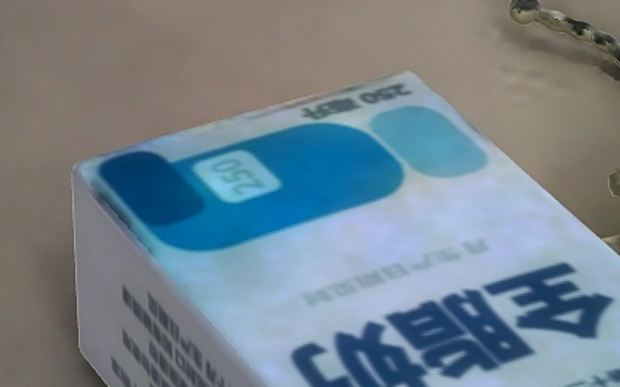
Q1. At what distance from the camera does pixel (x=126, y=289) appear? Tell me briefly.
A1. Its depth is about 0.437 m.

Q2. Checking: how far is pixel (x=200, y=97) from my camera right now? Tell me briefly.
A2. The depth is 0.537 m.

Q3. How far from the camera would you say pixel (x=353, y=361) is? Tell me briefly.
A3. I'd say 0.404 m.

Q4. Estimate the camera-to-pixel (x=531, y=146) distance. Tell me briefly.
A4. It's 0.525 m away.

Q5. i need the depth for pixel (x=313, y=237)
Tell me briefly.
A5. The camera is 0.429 m from pixel (x=313, y=237).

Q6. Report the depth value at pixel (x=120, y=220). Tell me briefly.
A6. Approximately 0.435 m.

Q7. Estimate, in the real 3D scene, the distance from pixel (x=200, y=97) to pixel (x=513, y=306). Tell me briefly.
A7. Roughly 0.136 m in a straight line.

